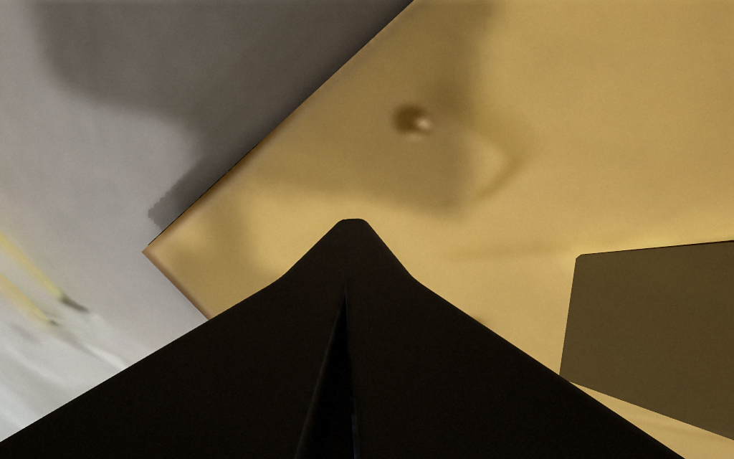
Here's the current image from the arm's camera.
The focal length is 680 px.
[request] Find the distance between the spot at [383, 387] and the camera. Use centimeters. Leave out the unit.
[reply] 4.6
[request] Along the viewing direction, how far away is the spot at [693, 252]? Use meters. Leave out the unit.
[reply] 0.142
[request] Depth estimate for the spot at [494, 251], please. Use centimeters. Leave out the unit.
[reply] 16.4
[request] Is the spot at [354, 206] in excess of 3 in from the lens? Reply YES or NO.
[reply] YES
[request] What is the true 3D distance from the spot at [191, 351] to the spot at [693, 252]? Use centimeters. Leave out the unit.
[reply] 12.1
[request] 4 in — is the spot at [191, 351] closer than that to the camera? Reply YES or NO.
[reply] YES
